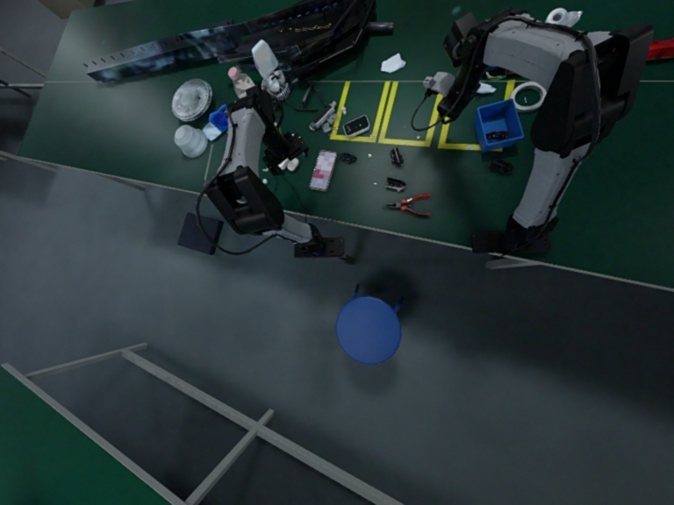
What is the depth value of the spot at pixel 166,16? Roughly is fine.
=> 124 centimeters
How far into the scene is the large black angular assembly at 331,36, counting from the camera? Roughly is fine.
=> 79 centimeters
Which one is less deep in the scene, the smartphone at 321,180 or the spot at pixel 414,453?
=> the smartphone at 321,180
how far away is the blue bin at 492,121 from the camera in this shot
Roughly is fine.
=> 69 centimeters
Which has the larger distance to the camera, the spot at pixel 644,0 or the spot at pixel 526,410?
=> the spot at pixel 526,410
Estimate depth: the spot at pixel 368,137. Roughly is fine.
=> 80 centimeters
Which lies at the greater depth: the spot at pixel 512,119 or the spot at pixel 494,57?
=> the spot at pixel 512,119
